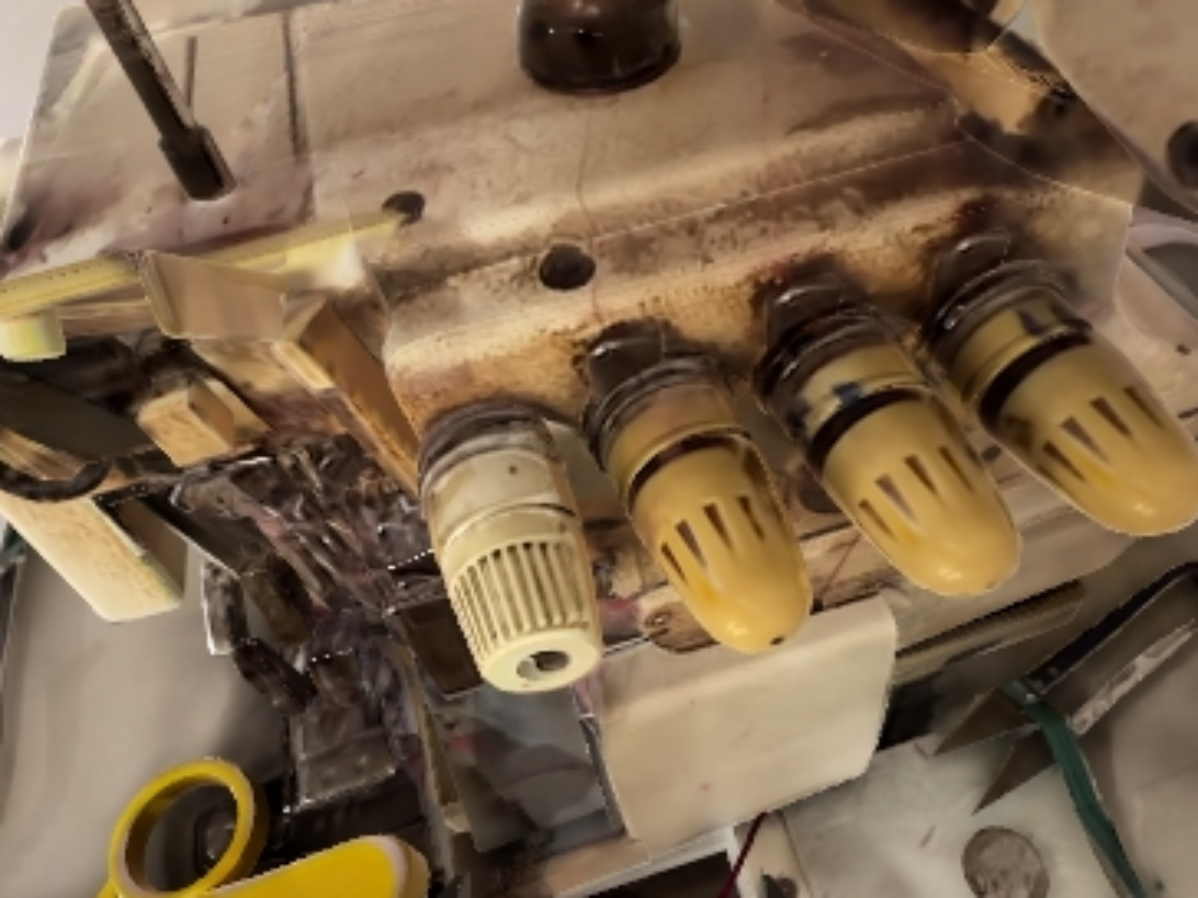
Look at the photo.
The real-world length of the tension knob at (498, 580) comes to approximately three centimetres.
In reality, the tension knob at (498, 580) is two centimetres wide.
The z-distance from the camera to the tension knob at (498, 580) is ten centimetres.
